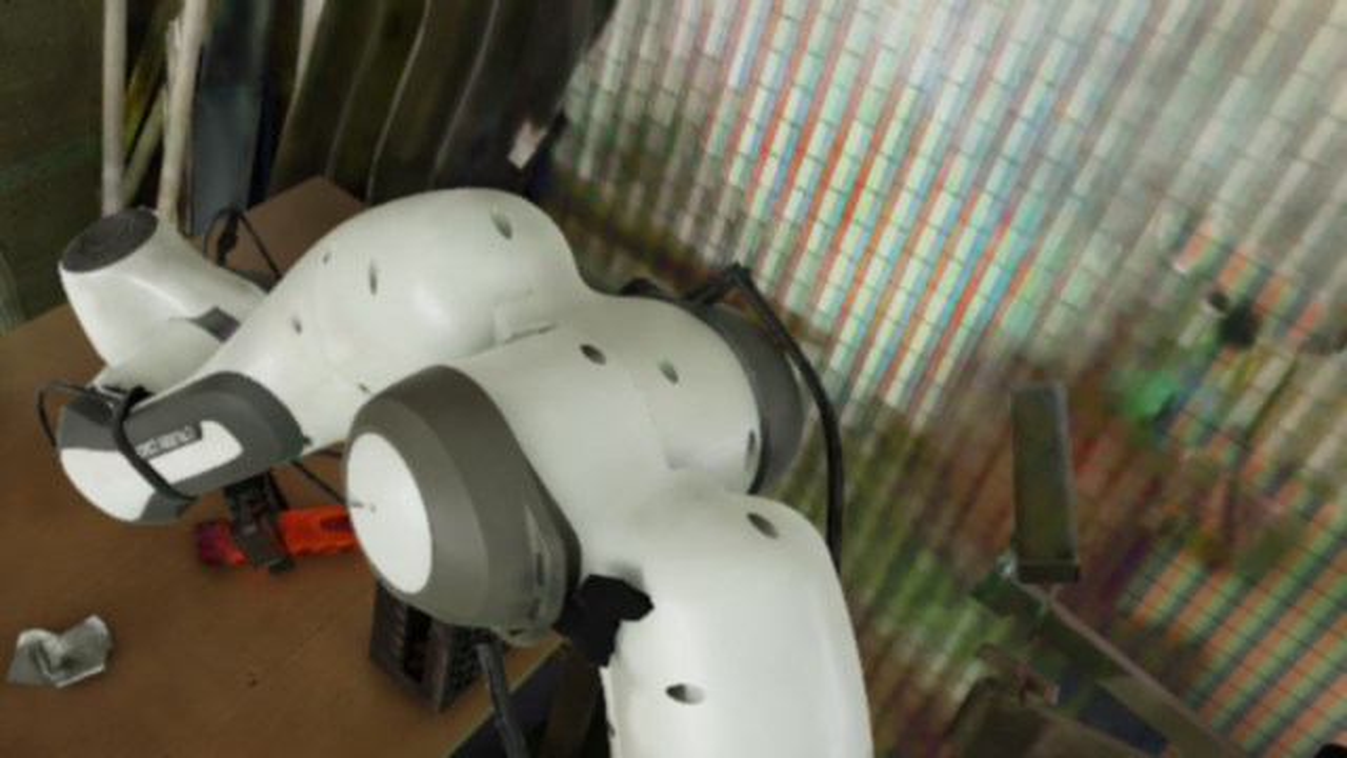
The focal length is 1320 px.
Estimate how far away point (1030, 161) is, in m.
1.270
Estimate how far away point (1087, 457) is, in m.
1.396
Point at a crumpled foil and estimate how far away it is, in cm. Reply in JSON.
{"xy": [51, 666], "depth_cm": 101.5}
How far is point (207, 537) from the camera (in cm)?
111.9
